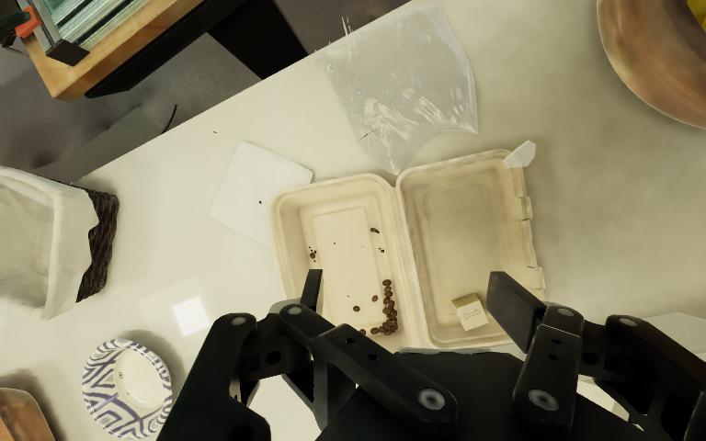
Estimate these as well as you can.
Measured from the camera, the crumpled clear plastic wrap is 0.367 m away.
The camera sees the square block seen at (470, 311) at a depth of 0.367 m.
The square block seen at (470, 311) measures 0.031 m across.
